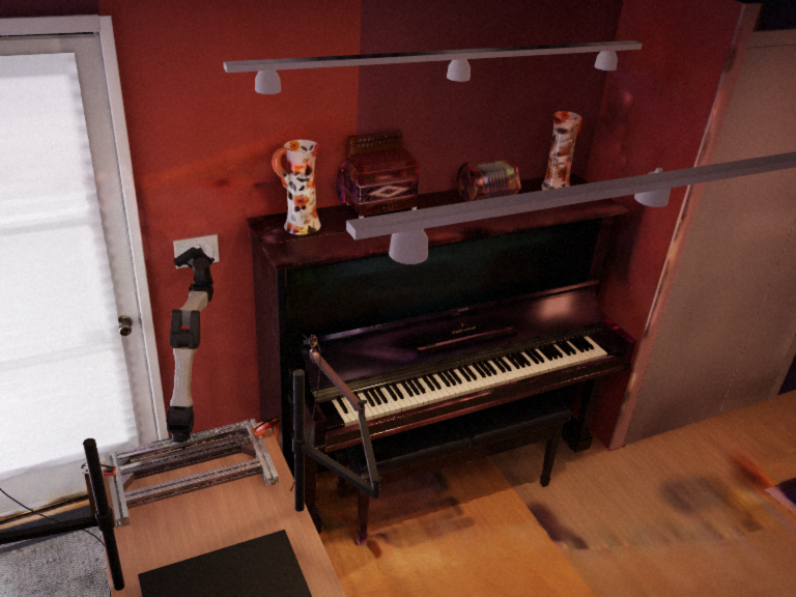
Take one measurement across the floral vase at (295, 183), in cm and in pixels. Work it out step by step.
Real span ≈ 34.9 cm
Opposite edges: (295, 140), (296, 234)
Span in the image = √((296 − 295)² + (234 − 140)²) = 94 px
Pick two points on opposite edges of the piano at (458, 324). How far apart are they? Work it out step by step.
Real span ≈ 18.9 cm
Opposite edges: (455, 308), (464, 353)
Span in the image = √((464 − 455)² + (353 − 308)²) = 46 px
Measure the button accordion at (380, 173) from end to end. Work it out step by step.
Real span ≈ 34.2 cm
Opposite edges: (336, 179), (418, 169)
Span in the image = √((418 − 336)² + (179 − 169)²) = 83 px
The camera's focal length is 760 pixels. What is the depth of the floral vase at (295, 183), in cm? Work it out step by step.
Distance = focal length × real span / span in the image = 760 × 34.9 / 94 = 282.2 cm
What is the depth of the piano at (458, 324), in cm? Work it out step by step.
Distance = focal length × real span / span in the image = 760 × 18.9 / 46 = 312.3 cm
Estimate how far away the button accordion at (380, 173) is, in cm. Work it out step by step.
Distance = focal length × real span / span in the image = 760 × 34.2 / 83 = 313.2 cm
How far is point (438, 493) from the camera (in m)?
3.566
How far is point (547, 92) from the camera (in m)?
3.313
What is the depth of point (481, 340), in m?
3.180
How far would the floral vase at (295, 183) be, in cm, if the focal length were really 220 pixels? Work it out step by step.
Distance = focal length × real span / span in the image = 220 × 34.9 / 94 = 81.7 cm
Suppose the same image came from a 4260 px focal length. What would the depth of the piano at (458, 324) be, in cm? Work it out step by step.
Distance = focal length × real span / span in the image = 4260 × 18.9 / 46 = 1750.3 cm
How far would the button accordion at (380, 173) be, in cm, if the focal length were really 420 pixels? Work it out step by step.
Distance = focal length × real span / span in the image = 420 × 34.2 / 83 = 173.1 cm
